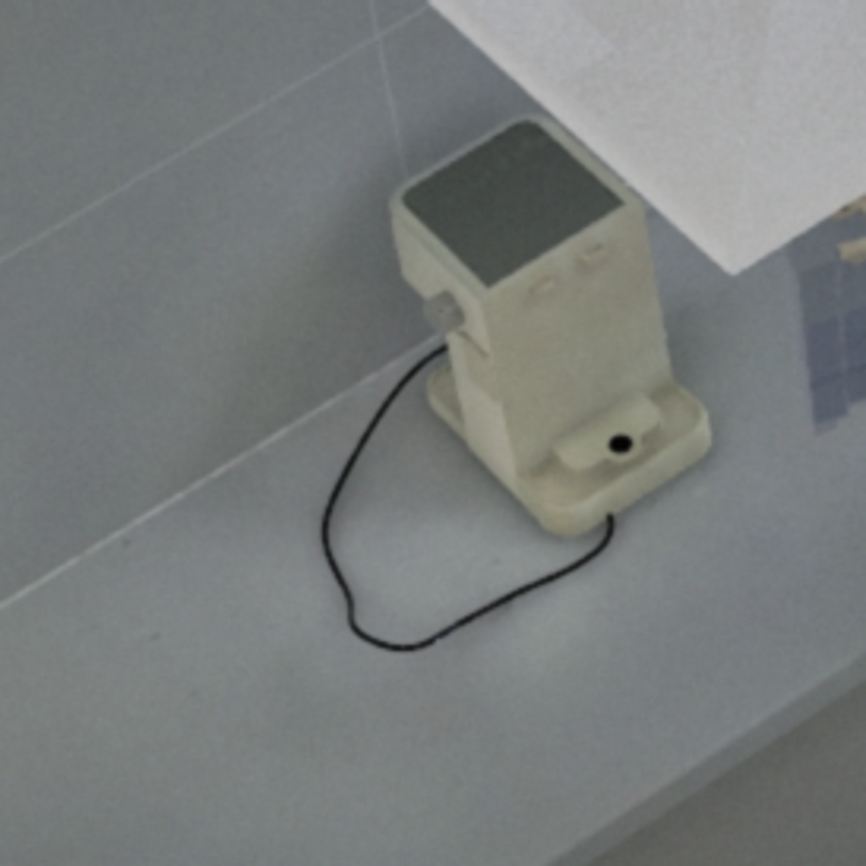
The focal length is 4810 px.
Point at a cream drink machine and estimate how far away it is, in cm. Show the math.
Location: (564, 415)
Opposite edges: (483, 132), (603, 521)
Size in pixels = sqrt((603 - 483)^2 + (521 - 132)^2) = 407 px
Real size ≈ 37.8 cm
Depth = focal length * real size / size in pixels = 4810 * 37.8 / 407 = 446.7 cm
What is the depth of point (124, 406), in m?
4.471
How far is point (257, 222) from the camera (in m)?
4.428
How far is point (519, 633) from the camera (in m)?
4.427
